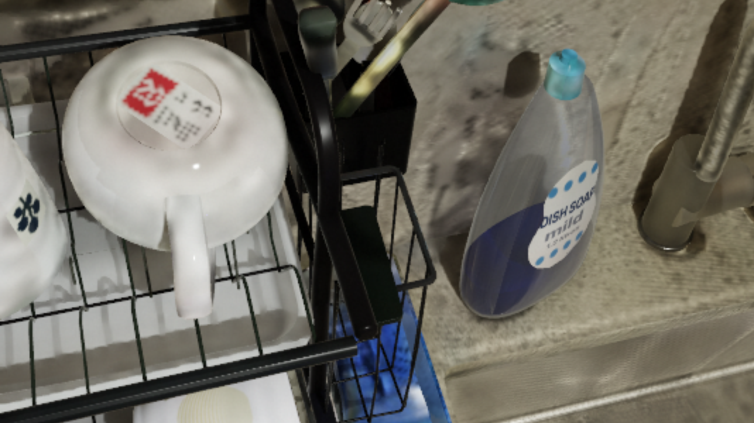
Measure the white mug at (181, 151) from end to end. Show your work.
True size ≈ 11.1 cm
Opposite edges: (101, 59), (249, 229)
Size in pixels = √((249 − 101)² + (229 − 59)²) = 225 px
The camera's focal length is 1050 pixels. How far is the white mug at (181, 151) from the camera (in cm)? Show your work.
Distance from the camera = focal length × true size / size in pixels = 1050 × 11.1 / 225 = 51.8 cm
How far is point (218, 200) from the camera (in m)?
0.501
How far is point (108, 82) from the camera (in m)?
0.506
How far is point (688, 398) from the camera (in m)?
1.057
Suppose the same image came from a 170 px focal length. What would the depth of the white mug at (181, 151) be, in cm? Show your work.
Distance from the camera = focal length × true size / size in pixels = 170 × 11.1 / 225 = 8.4 cm
